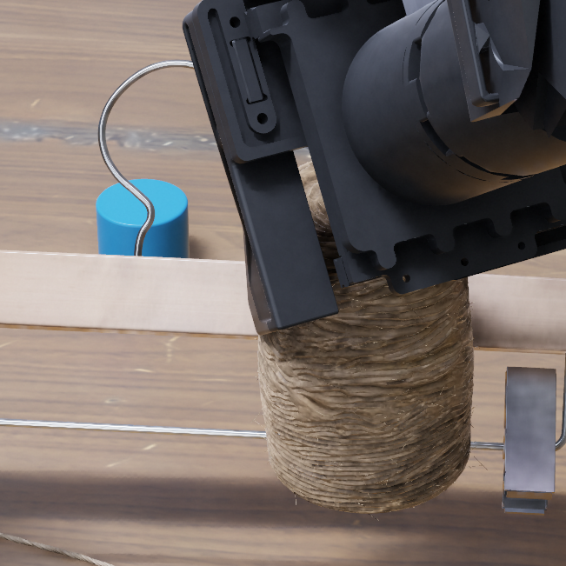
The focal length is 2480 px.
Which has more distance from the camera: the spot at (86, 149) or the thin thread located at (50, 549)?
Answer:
spot at (86, 149)
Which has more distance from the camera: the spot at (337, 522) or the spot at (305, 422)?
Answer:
spot at (337, 522)
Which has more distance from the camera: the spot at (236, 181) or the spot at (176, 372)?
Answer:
spot at (176, 372)
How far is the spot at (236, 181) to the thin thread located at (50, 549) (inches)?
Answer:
9.3
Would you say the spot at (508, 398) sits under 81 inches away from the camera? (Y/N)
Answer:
Y
